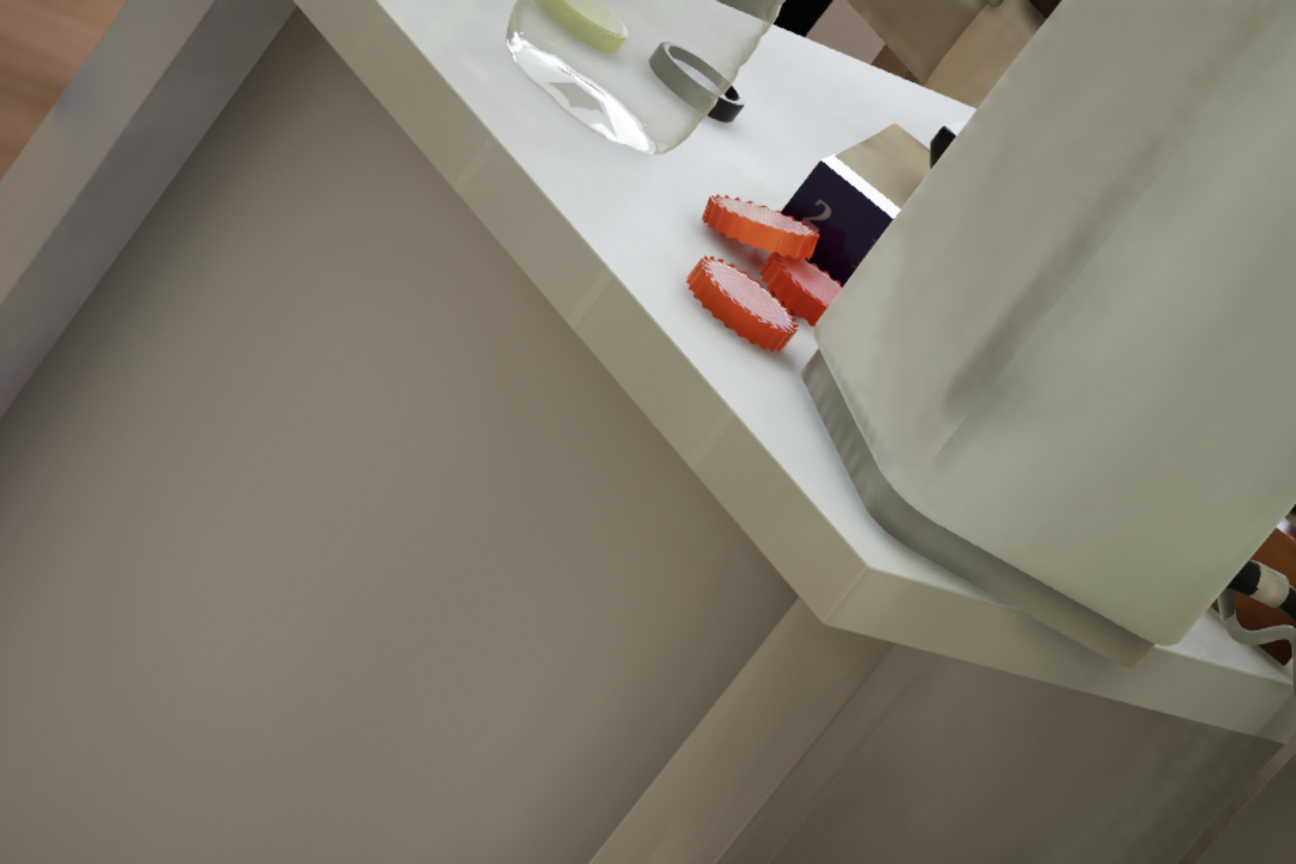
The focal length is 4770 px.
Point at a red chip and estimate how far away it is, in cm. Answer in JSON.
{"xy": [768, 311], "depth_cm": 127.1}
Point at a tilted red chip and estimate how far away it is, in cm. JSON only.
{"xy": [753, 219], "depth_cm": 131.8}
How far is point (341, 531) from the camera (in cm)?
134.0
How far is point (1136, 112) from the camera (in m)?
1.175
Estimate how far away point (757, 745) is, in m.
1.229
